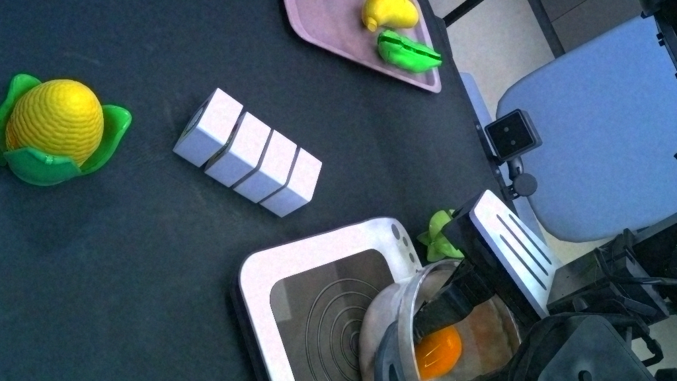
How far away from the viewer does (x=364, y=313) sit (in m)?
0.331

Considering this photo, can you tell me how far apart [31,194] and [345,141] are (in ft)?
0.829

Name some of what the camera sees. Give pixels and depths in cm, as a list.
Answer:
- toy corn cob (84, 131): 21.6 cm
- green toy vegetable (387, 51): 50.2 cm

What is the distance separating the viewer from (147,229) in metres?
0.286

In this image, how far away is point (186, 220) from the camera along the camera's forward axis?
30.5cm

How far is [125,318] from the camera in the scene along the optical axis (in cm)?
26.1

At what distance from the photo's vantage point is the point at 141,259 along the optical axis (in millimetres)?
278

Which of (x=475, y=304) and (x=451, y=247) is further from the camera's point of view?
(x=451, y=247)

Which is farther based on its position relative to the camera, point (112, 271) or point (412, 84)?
point (412, 84)

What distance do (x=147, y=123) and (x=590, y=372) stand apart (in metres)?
0.280

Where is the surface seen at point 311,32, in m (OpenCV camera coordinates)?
(-0.026, -0.150, 0.457)

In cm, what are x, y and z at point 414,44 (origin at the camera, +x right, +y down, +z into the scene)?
(8.4, -16.1, 52.8)

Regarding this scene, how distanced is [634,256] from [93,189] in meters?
0.291

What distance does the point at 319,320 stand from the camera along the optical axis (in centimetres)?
30.4

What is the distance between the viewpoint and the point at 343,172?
0.418 m

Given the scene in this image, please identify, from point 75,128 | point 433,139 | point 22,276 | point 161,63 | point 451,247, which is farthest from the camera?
point 433,139

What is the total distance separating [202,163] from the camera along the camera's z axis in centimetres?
31.8

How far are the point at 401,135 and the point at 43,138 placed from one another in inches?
13.71
